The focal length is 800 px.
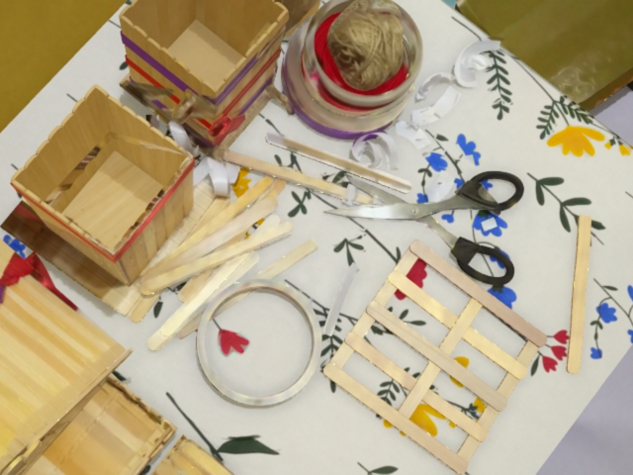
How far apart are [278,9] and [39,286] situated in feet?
0.682

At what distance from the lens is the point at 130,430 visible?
0.496m

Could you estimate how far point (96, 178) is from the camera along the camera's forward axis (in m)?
0.525

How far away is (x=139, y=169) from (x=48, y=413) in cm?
19.0

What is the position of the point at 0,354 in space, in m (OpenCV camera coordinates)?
(-0.159, 0.059, 0.401)

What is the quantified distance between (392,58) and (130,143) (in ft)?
0.585

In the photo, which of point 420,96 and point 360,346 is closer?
point 360,346

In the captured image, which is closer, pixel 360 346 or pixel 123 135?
pixel 123 135

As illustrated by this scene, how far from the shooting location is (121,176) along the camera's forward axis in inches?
20.78

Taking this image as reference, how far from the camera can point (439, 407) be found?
532mm

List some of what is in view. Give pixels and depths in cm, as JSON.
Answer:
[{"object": "loose tan wooden stick", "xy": [579, 307], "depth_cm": 56.0}, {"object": "tape roll", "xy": [309, 59], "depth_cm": 53.2}, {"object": "light wooden stick lattice panel", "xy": [428, 348], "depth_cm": 53.7}, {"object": "wooden stick box", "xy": [146, 195], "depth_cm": 52.8}, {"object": "black handled scissors", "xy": [464, 252], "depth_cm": 54.9}]

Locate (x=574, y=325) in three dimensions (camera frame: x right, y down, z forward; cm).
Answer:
(17.8, 6.0, 55.6)

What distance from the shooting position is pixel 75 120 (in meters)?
0.433

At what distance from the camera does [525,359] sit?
547mm

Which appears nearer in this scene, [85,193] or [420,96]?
[85,193]

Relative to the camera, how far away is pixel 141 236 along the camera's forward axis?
44.5cm

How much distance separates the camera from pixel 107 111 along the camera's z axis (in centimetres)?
45.4

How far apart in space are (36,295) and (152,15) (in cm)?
18.2
